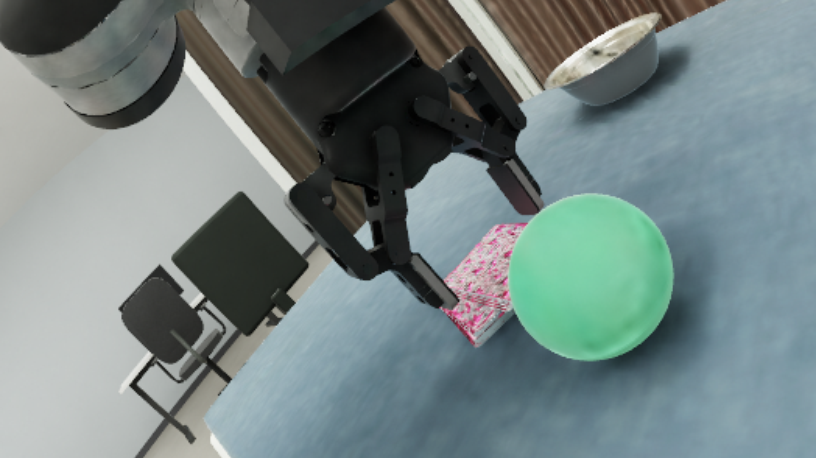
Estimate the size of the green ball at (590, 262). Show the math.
Physical span ~ 5.9 cm
Edges: (590, 193), (590, 361)
Span in the image = 361 - 193 = 168 px
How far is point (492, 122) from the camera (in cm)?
28.0
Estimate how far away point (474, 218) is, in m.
0.407
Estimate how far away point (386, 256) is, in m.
0.228
